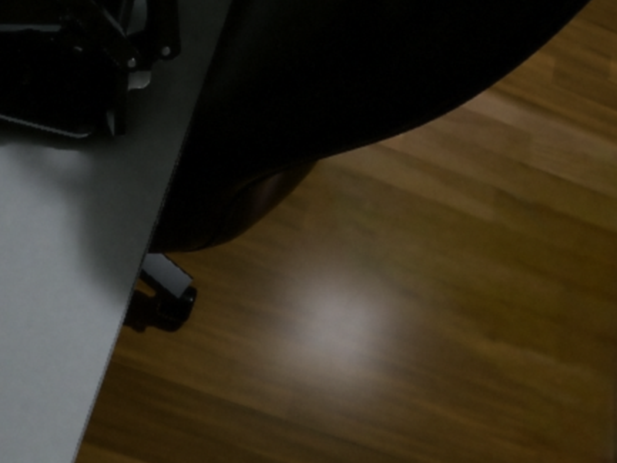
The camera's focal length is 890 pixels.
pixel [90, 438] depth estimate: 45.2 inches
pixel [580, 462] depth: 52.9 inches
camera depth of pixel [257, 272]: 51.5 inches
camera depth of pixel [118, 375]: 46.9 inches
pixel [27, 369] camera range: 17.2 inches
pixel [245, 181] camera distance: 21.6 inches
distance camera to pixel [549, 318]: 56.2 inches
